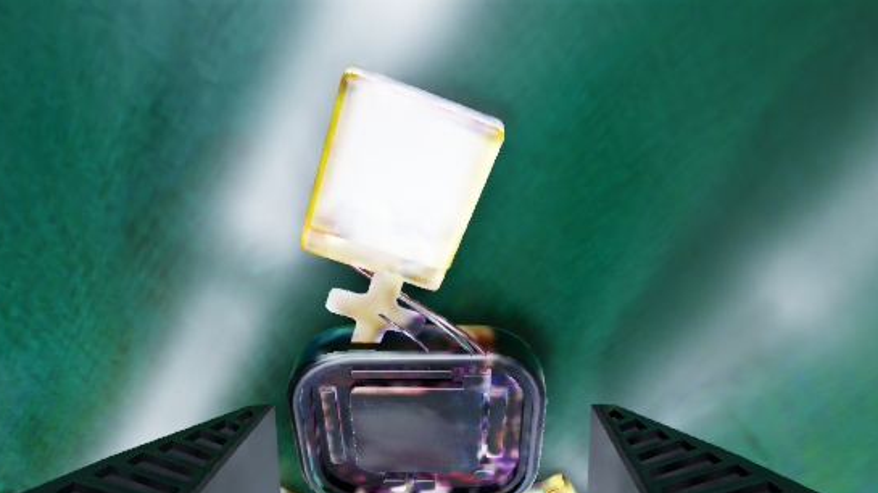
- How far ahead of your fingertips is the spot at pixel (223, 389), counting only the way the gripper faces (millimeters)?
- Close to 10 millimetres.
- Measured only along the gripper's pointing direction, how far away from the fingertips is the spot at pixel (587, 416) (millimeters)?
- Approx. 14 millimetres.
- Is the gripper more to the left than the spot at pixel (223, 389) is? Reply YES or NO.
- NO
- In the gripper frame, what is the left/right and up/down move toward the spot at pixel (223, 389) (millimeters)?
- Move the gripper 42 millimetres to the left and 12 millimetres up.
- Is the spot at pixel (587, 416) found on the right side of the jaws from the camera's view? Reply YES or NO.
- YES
